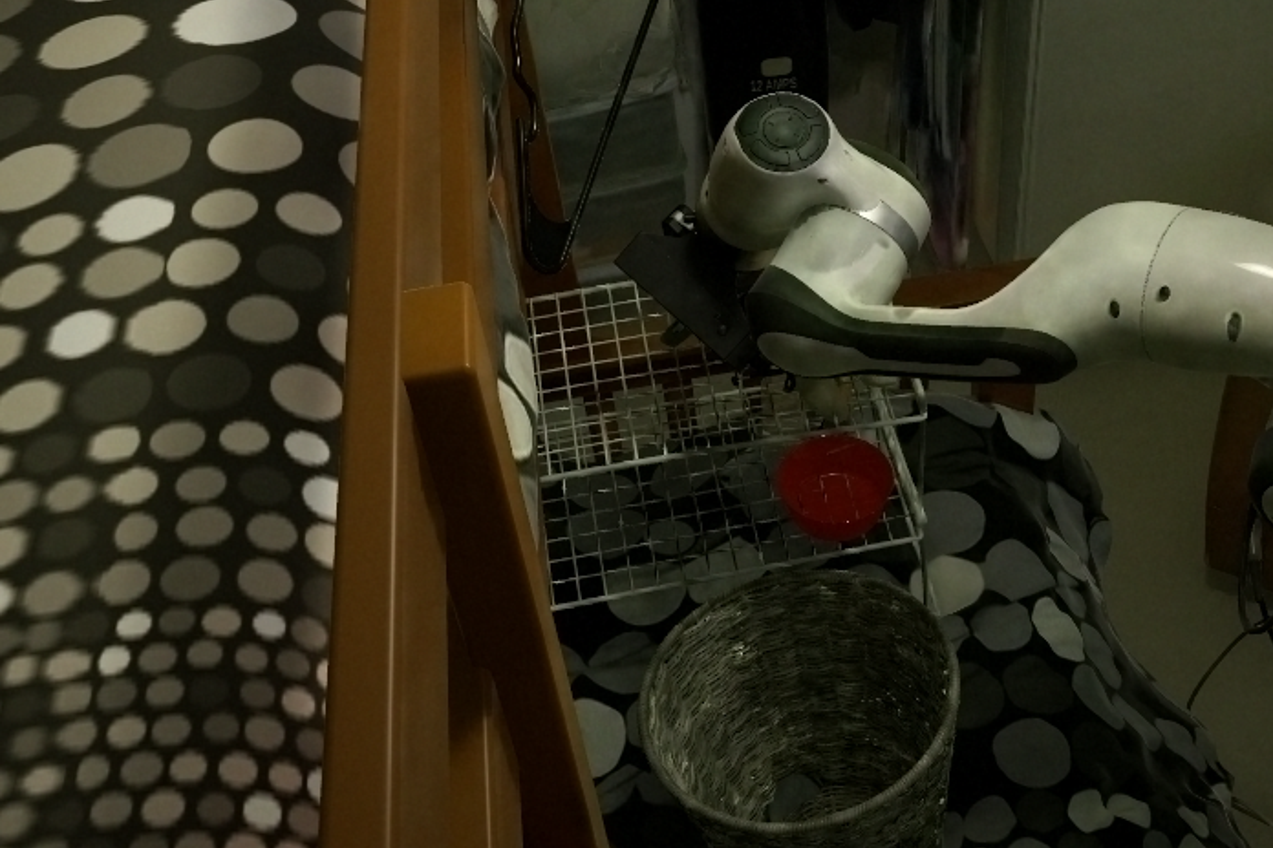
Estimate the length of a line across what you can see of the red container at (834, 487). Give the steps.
True size ≈ 11.7 cm
Edge pixels: (777, 487), (892, 487)
Apparent size = 892 - 777 = 115 px
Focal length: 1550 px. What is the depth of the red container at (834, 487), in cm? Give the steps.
Distance from the camera = focal length · true size / apparent size = 1550 · 11.7 / 115 = 157.7 cm
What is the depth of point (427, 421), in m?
0.51
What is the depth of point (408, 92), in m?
0.63
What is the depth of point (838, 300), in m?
1.14
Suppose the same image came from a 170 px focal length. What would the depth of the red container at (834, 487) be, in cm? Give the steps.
Distance from the camera = focal length · true size / apparent size = 170 · 11.7 / 115 = 17.3 cm
